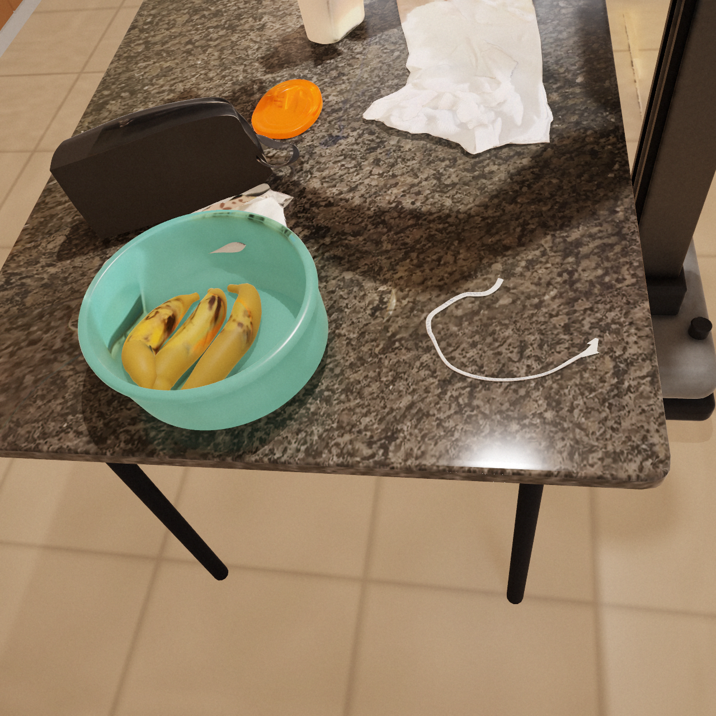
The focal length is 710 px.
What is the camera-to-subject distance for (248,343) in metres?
0.796

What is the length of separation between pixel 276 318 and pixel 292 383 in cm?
13.0

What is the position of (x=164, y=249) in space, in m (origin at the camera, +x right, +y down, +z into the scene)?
(-0.229, -0.128, 0.837)

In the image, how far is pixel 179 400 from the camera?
0.683 m

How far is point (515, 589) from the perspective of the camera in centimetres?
129.5

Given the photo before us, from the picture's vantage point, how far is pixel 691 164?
46.25 inches

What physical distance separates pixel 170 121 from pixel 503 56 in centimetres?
51.7

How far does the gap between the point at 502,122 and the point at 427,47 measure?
226 millimetres

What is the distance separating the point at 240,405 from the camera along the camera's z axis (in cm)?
71.0

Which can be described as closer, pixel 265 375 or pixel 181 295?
pixel 265 375

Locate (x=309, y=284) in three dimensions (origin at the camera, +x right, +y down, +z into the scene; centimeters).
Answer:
(-5.1, -7.7, 74.0)

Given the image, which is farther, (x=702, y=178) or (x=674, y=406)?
(x=674, y=406)

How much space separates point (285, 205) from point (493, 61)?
402mm

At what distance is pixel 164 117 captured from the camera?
0.871m

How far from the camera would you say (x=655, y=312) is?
1449 millimetres

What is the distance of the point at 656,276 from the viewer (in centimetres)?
140.2

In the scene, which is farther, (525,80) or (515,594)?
(515,594)
